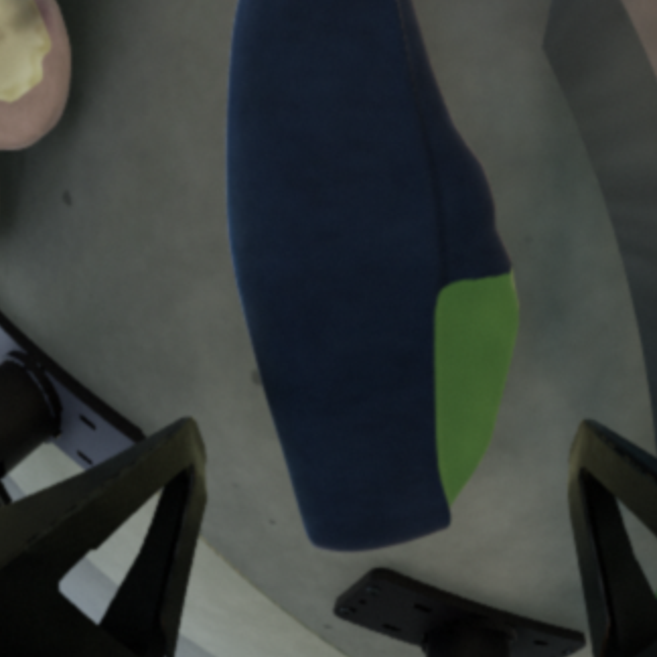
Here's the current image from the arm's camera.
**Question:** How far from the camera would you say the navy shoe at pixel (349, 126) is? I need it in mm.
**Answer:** 78

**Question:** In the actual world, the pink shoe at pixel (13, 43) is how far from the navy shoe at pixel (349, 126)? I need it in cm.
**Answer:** 19.5

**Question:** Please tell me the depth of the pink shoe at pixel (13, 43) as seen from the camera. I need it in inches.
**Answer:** 5.3

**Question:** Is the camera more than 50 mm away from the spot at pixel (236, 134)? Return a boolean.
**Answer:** True

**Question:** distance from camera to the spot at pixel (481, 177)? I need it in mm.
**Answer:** 92

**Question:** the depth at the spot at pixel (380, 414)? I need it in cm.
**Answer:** 11.7

